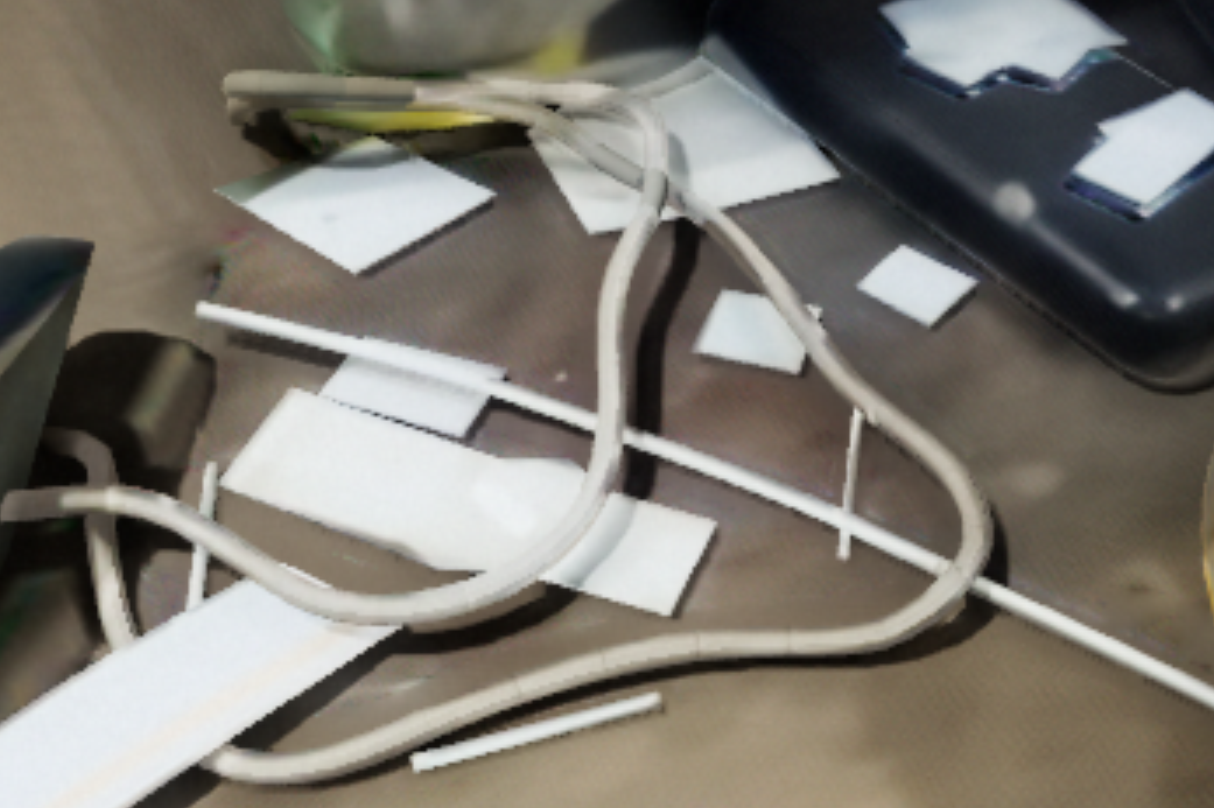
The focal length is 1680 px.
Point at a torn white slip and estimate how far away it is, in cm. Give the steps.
Pixel: (1026, 22)
Opposite edges: (904, 38), (1104, 22)
Apparent size = √((1104 − 904)² + (38 − 22)²) = 201 px
True size ≈ 4.7 cm
Depth = focal length × true size ÷ apparent size = 1680 × 4.7 ÷ 201 = 39.3 cm
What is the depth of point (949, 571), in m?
0.273
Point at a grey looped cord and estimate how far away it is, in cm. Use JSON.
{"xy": [390, 743], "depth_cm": 25.8}
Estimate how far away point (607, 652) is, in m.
0.268
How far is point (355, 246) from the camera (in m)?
0.345
